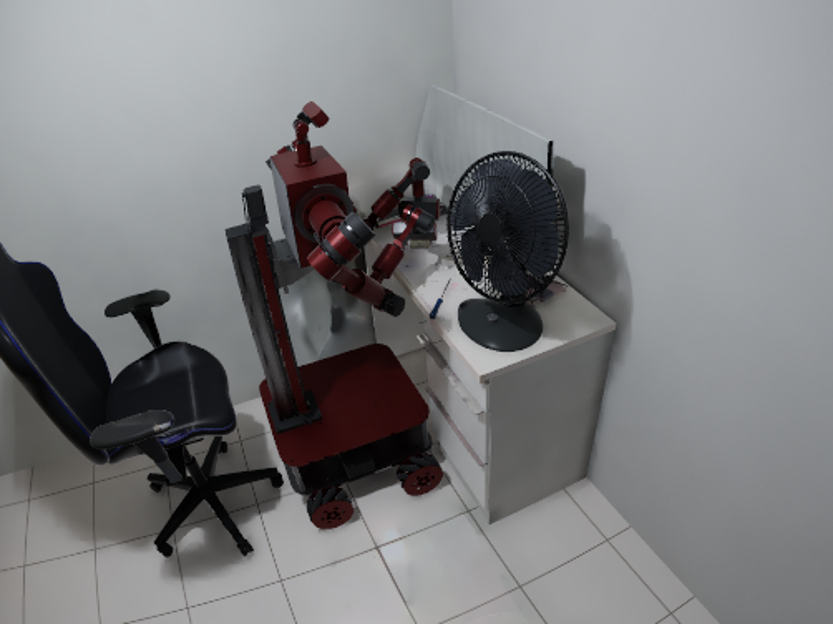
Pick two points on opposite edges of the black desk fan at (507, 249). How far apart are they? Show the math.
Actual size: about 58.2 cm
Endpoints: (507, 151), (507, 351)
Size in pixels = 351 - 151 = 200 px
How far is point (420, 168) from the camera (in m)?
1.959
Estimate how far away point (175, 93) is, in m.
1.725
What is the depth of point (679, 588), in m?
1.687
